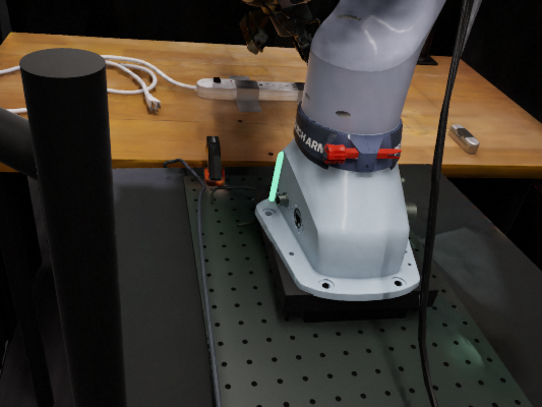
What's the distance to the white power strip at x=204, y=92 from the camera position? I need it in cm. 106.4 cm
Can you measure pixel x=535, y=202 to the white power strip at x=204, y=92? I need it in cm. 81.2 cm
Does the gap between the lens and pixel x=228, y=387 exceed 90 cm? no
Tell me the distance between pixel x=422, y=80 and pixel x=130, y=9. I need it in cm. 75.8 cm
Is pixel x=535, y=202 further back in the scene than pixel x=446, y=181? yes
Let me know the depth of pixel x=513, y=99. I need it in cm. 132.3 cm
